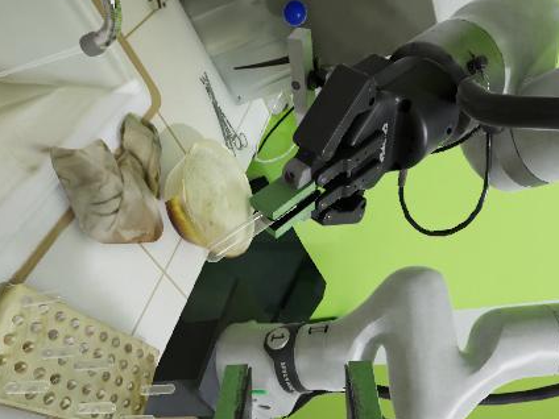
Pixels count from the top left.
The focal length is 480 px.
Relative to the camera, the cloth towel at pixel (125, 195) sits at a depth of 65.3cm.
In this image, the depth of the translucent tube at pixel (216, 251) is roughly 29.1cm.
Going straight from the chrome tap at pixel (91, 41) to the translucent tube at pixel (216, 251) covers 27.1cm.
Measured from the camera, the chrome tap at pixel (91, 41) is 45.9cm away.
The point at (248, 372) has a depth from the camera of 14.4cm.
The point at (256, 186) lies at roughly 114.0cm from the camera.
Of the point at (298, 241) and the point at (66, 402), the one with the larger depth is the point at (298, 241).
